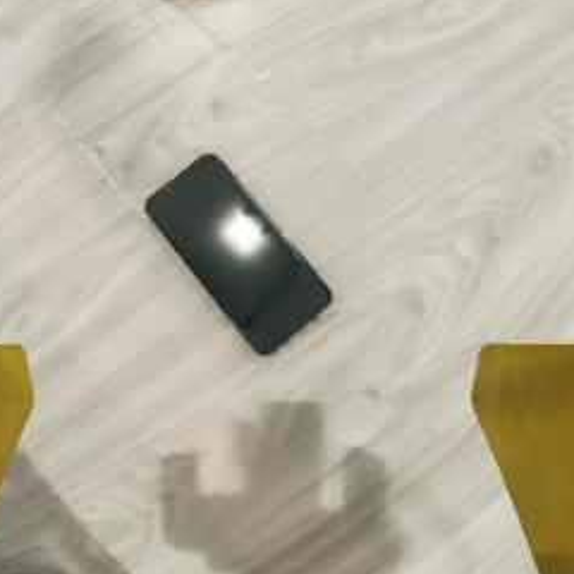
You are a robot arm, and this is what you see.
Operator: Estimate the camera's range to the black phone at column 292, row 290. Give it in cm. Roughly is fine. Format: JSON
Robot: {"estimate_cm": 31}
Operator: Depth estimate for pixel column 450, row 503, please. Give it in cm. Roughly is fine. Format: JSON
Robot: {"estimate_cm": 31}
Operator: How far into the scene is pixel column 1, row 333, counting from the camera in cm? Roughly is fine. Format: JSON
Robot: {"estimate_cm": 31}
